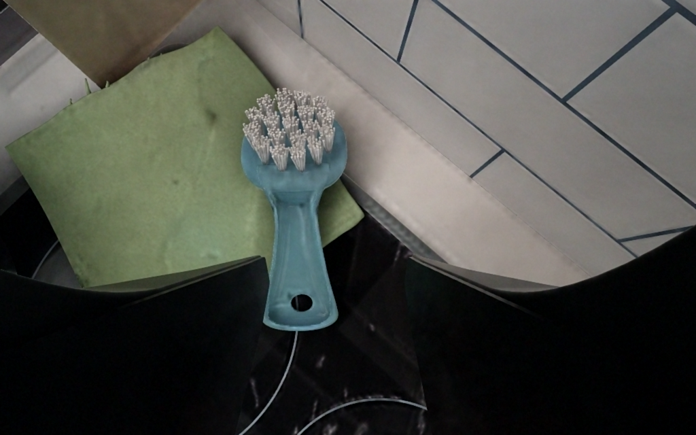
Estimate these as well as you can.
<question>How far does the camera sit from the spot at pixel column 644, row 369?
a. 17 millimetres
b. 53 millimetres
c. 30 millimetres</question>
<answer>c</answer>
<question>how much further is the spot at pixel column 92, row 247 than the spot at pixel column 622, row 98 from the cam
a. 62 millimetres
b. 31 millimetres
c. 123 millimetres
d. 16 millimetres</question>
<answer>a</answer>
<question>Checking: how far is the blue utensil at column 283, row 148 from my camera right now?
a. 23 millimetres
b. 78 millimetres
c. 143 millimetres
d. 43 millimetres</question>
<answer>c</answer>
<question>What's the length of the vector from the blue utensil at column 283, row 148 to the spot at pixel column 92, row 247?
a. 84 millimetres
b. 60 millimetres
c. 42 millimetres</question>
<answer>a</answer>
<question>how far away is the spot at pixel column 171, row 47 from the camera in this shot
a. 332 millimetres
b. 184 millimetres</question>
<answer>b</answer>
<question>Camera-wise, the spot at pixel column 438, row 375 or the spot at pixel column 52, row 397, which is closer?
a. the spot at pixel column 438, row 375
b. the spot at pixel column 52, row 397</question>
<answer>b</answer>
